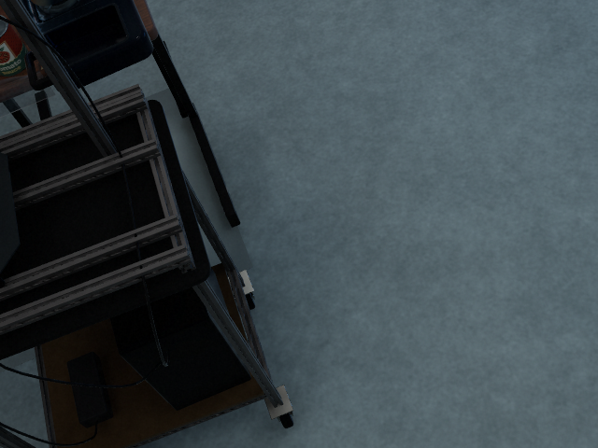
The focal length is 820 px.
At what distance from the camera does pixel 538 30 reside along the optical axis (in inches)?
83.68

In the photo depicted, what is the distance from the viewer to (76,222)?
1238 mm

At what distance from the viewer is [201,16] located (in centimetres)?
239.1

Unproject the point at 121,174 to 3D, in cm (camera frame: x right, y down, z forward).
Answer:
(-27.5, -7.7, 126.9)

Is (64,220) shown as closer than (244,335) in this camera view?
Yes

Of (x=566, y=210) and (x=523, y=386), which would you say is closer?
(x=523, y=386)

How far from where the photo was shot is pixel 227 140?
7.011ft

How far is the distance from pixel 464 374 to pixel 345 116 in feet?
2.458

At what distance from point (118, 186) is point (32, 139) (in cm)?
16.6

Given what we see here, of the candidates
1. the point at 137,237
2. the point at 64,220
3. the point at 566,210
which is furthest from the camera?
the point at 566,210

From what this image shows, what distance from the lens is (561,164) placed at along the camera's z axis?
6.266 feet

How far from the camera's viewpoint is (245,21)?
234.7 cm

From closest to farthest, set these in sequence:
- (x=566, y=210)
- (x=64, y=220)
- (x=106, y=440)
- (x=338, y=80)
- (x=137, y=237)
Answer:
(x=137, y=237) → (x=64, y=220) → (x=106, y=440) → (x=566, y=210) → (x=338, y=80)

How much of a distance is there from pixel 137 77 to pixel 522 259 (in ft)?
3.875

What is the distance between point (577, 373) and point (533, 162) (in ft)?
1.713

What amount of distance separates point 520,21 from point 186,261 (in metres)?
1.388

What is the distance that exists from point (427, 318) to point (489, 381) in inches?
7.40

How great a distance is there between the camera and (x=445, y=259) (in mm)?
1842

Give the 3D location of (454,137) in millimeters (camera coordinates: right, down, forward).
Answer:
(380, -211, 2005)

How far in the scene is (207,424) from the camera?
1.752 m

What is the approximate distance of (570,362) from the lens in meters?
1.671

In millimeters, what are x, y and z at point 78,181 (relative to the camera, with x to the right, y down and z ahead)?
(-335, -64, 1243)

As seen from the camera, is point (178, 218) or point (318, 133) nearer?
point (178, 218)
